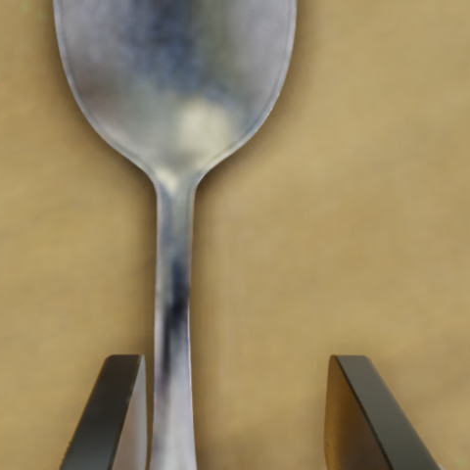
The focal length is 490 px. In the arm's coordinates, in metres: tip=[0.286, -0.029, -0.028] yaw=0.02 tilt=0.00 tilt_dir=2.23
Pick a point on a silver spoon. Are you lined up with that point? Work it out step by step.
Silver spoon: pixel (184, 88)
Where the gripper would land: (231, 352)
Gap right in the picture: about -0.010 m
Gap up in the picture: about 0.056 m
Picture right, in the arm's axes = (cos(yaw), sin(yaw)) = (cos(0.02), sin(0.02)) = (1.000, 0.020)
Picture up, in the arm's axes = (-sin(yaw), cos(yaw)) = (-0.020, 1.000)
Move = gap right * picture right + gap up * picture up = -0.010 * (1.000, 0.020) + 0.056 * (-0.020, 1.000) = (-0.011, 0.056) m
Target = tip + move = (0.286, -0.029) + (-0.011, 0.056) = (0.275, 0.027) m
Length of the move = sqrt((-0.011)^2 + 0.056^2) = 0.057 m
Lined up (within 0.02 m)? 0.057 >= 0.02, so no
